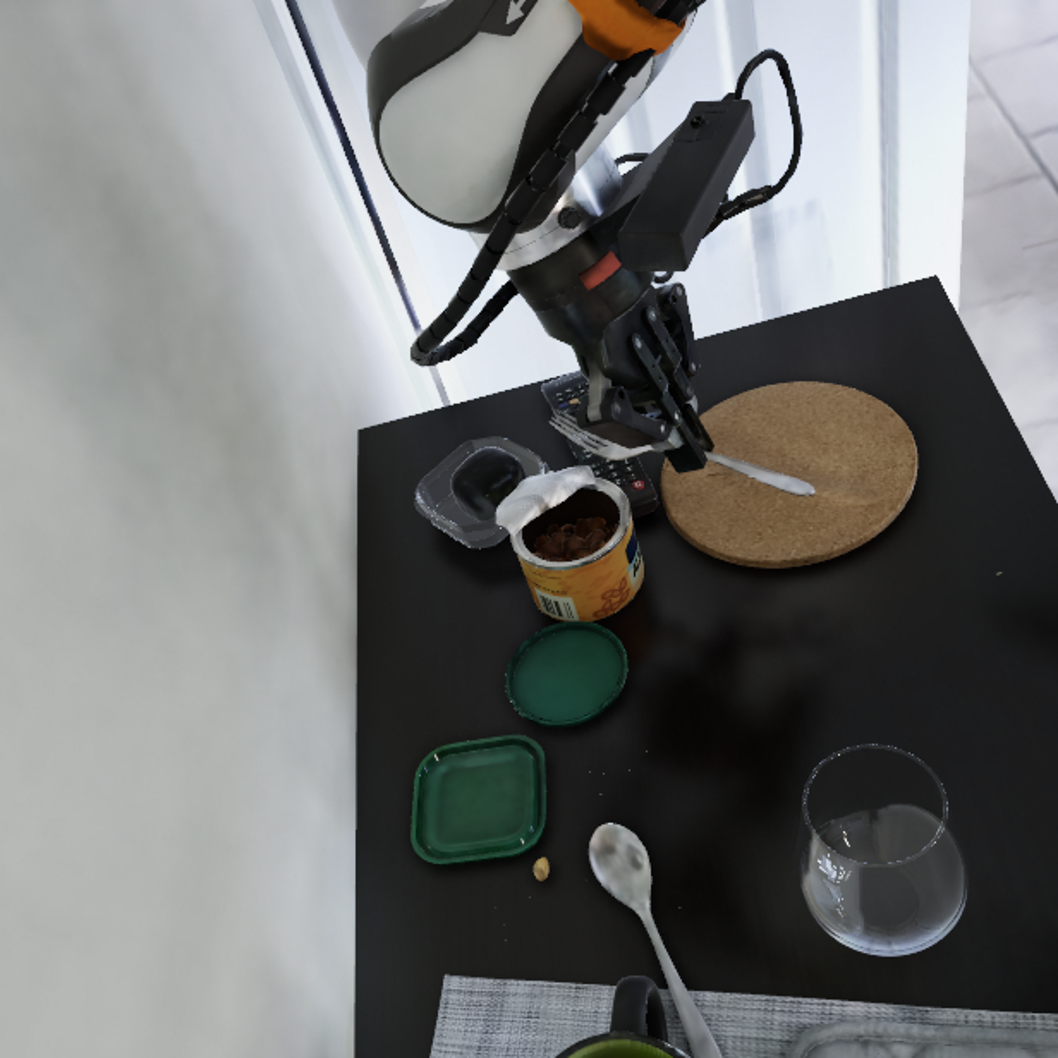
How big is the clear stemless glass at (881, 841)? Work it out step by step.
True size ≈ 10.9 cm
Endpoints: (881, 745), (881, 956)
Size in the image = 956 - 745 = 211 px
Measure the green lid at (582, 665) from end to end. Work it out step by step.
True size ≈ 8.7 cm
Endpoints: (510, 702), (623, 645)
Size in the image = √((623 - 510)² + (702 - 645)²) = 127 px
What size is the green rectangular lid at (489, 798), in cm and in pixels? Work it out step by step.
True size ≈ 9.0 cm
Endpoints: (412, 807), (545, 792)
Size in the image = √((545 - 412)² + (807 - 792)²) = 134 px
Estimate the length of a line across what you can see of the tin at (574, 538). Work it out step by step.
True size ≈ 11.1 cm
Endpoints: (544, 474), (612, 616)
Size in the image = √((612 - 544)² + (616 - 474)²) = 157 px
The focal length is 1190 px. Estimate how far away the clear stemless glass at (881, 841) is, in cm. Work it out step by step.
Distance from the camera = focal length × true size / size in the image = 1190 × 10.9 / 211 = 61.5 cm
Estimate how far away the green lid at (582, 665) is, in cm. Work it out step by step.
Distance from the camera = focal length × true size / size in the image = 1190 × 8.7 / 127 = 81.5 cm
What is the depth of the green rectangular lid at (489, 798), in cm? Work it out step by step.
Distance from the camera = focal length × true size / size in the image = 1190 × 9.0 / 134 = 79.9 cm
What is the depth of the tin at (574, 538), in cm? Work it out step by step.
Distance from the camera = focal length × true size / size in the image = 1190 × 11.1 / 157 = 84.1 cm
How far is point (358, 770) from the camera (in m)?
0.823
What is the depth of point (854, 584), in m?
0.805
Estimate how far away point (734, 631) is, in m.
0.809
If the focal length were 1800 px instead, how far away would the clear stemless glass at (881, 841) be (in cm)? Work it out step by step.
Distance from the camera = focal length × true size / size in the image = 1800 × 10.9 / 211 = 93.0 cm
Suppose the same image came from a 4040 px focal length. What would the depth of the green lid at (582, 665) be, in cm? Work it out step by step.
Distance from the camera = focal length × true size / size in the image = 4040 × 8.7 / 127 = 276.8 cm
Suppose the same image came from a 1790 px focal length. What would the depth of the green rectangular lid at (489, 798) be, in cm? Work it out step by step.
Distance from the camera = focal length × true size / size in the image = 1790 × 9.0 / 134 = 120.2 cm
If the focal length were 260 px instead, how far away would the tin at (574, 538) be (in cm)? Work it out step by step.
Distance from the camera = focal length × true size / size in the image = 260 × 11.1 / 157 = 18.4 cm
